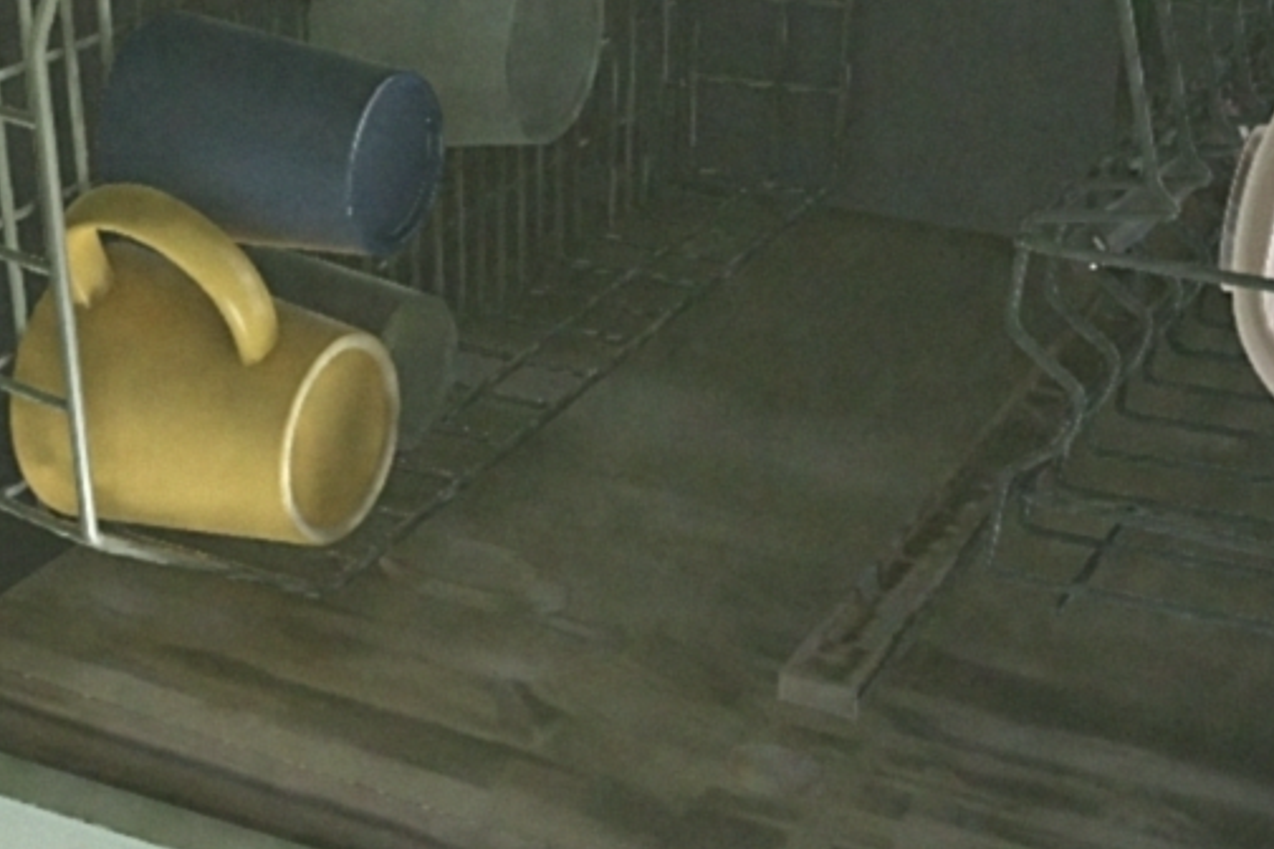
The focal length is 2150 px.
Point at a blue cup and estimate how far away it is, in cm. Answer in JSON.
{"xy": [170, 120], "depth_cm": 66.8}
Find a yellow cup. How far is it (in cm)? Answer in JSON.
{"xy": [304, 458], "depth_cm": 65.8}
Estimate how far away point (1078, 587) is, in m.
0.629
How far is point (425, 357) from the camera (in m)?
0.760
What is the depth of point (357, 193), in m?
0.660
